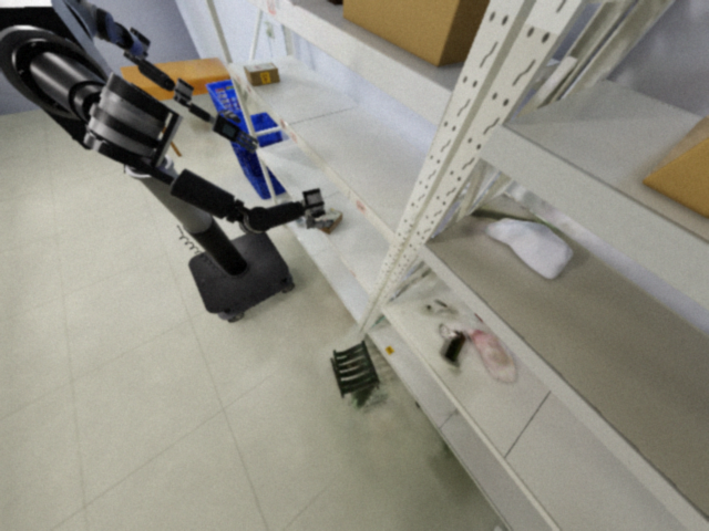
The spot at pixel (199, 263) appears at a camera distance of 64 in.
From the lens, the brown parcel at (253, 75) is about 39 in away.
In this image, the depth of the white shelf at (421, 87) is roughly 14 in.
